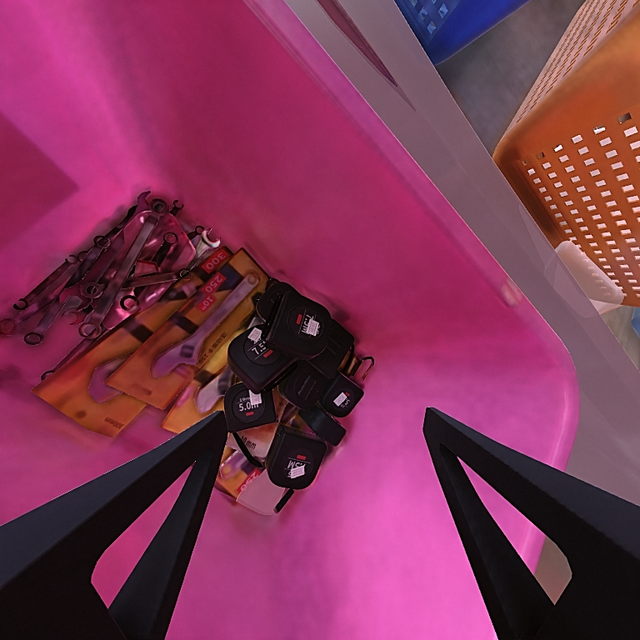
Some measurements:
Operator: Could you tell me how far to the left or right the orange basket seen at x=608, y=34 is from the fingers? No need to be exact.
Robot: Right by 16cm
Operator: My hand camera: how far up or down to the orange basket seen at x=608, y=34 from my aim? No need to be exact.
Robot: Up by 18cm
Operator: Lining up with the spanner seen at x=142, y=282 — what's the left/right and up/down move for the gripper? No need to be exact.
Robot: Left by 24cm, up by 1cm
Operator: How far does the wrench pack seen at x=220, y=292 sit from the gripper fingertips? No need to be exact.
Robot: About 31cm
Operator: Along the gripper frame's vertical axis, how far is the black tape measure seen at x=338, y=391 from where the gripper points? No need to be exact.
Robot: Down by 17cm
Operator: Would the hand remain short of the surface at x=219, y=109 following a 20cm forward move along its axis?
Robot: No
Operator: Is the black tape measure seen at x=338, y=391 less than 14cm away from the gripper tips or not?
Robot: No
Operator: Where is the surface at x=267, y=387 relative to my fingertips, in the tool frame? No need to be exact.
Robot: Left by 7cm, down by 12cm, forward by 19cm
